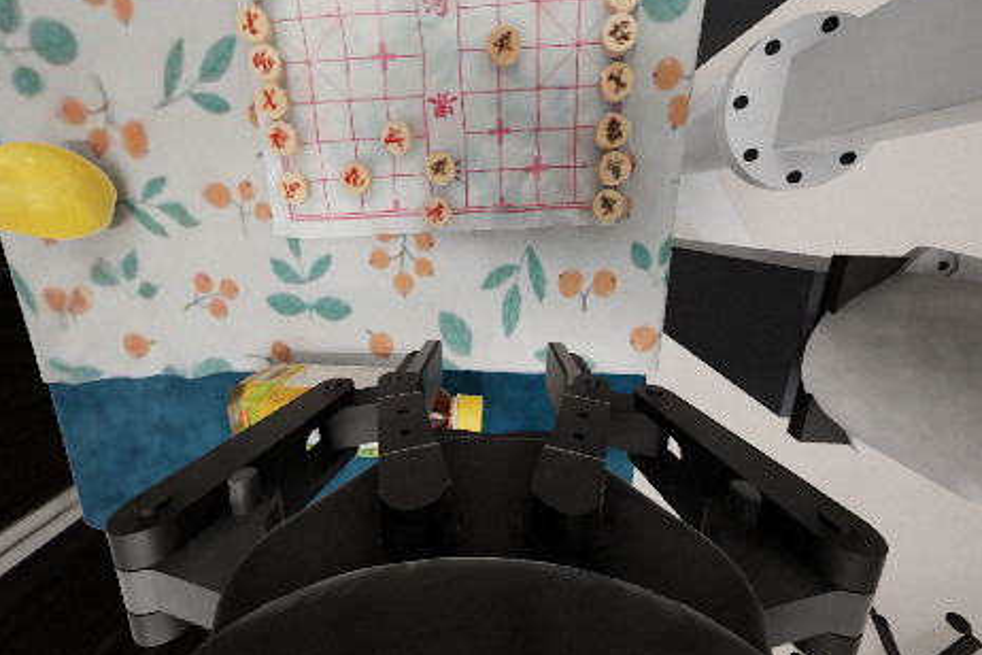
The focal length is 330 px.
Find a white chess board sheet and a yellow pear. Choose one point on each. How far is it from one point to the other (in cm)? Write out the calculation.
White chess board sheet: at (366, 9), depth: about 24.4 cm
Yellow pear: at (18, 179), depth: about 22.5 cm
Gap in the image plane: about 26.8 cm
Depth gap = 24.4 - 22.5 = 1.9 cm
Straight-line distance = sqrt(gap in the image plane^2 + depth gap^2) = sqrt(26.8^2 + 1.9^2) = 26.9 cm
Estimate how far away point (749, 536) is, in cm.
6.4
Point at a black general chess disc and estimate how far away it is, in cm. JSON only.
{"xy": [621, 35], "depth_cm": 23.2}
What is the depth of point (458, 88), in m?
0.25
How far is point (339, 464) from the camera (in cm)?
10.1
